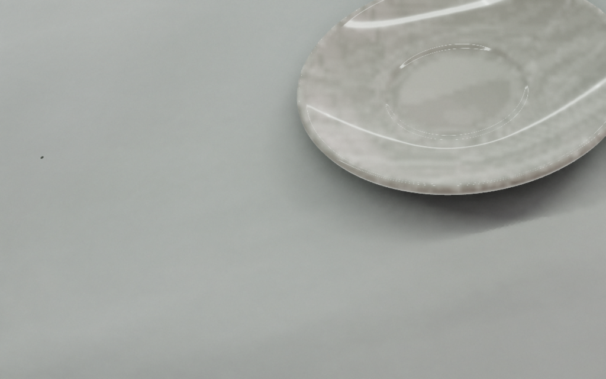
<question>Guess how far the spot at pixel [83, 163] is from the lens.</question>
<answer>12.6 inches.</answer>
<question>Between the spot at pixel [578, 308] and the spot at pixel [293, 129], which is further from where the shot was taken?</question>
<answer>The spot at pixel [293, 129].</answer>
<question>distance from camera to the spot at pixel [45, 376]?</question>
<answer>9.4 inches.</answer>
